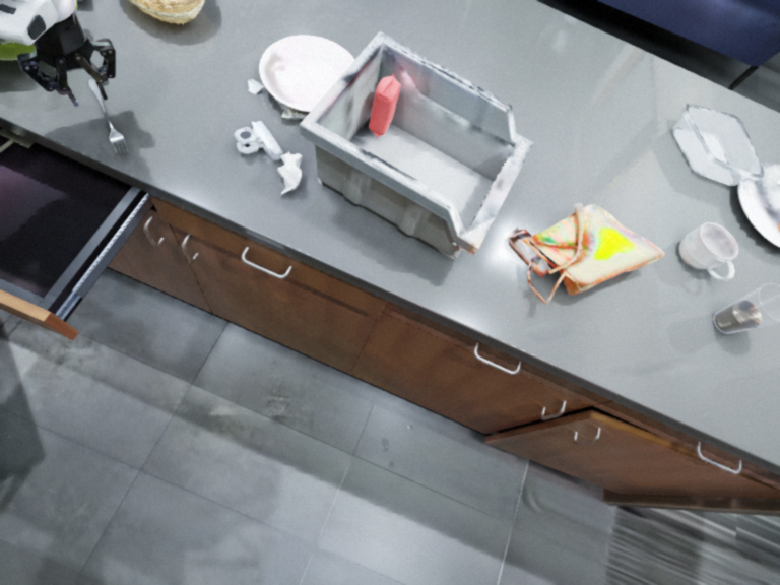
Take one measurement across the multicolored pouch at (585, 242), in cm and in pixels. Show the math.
Real span ≈ 14.9 cm
Edge pixels: (573, 213), (601, 282)
Apparent span = √((601 − 573)² + (282 − 213)²) = 74 px
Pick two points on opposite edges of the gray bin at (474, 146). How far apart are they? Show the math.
Real span ≈ 36.3 cm
Edge pixels: (324, 95), (505, 196)
Apparent span = √((505 − 324)² + (196 − 95)²) = 207 px
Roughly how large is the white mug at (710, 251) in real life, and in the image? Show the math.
Real span ≈ 9.6 cm
Edge pixels: (702, 268), (723, 227)
Apparent span = √((723 − 702)² + (268 − 227)²) = 46 px
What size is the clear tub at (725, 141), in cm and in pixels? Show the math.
Real span ≈ 21.4 cm
Edge pixels: (696, 104), (736, 184)
Apparent span = √((736 − 696)² + (184 − 104)²) = 89 px
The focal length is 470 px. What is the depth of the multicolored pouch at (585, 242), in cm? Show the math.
Distance from the camera = focal length × real span / apparent span = 470 × 14.9 / 74 = 94.6 cm
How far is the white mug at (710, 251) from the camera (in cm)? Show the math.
Distance from the camera = focal length × real span / apparent span = 470 × 9.6 / 46 = 98.1 cm
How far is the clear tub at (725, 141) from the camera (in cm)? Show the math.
Distance from the camera = focal length × real span / apparent span = 470 × 21.4 / 89 = 113.0 cm
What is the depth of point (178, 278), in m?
1.412
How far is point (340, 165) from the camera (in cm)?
84.5
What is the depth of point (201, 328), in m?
1.696
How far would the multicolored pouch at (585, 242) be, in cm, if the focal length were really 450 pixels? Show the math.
Distance from the camera = focal length × real span / apparent span = 450 × 14.9 / 74 = 90.6 cm
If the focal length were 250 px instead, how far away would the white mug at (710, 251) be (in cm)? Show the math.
Distance from the camera = focal length × real span / apparent span = 250 × 9.6 / 46 = 52.2 cm
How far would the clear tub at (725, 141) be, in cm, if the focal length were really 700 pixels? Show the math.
Distance from the camera = focal length × real span / apparent span = 700 × 21.4 / 89 = 168.3 cm
